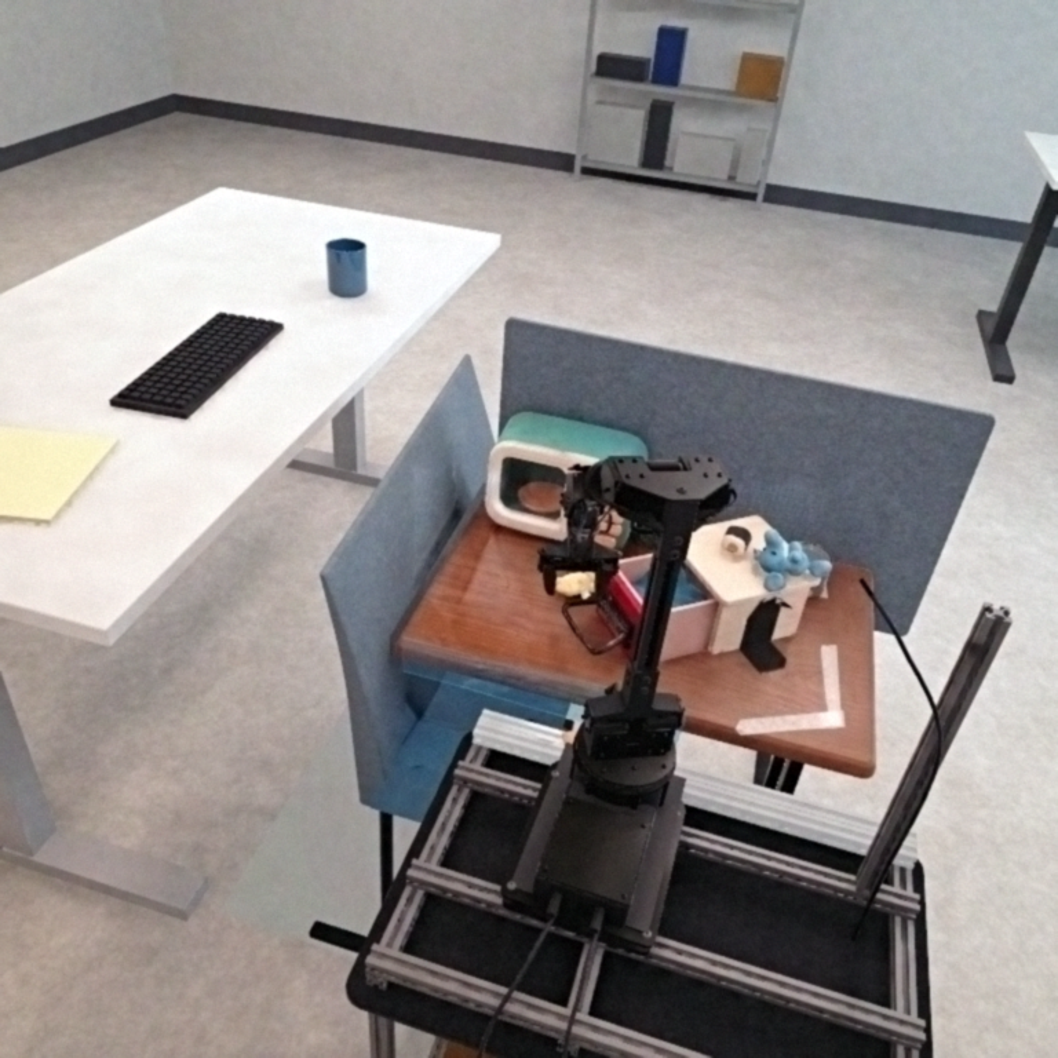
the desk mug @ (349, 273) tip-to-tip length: 0.12 m
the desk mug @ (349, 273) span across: 0.08 m
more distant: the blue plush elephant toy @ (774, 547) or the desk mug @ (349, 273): The desk mug
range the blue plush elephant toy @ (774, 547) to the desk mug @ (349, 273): 1.08 m
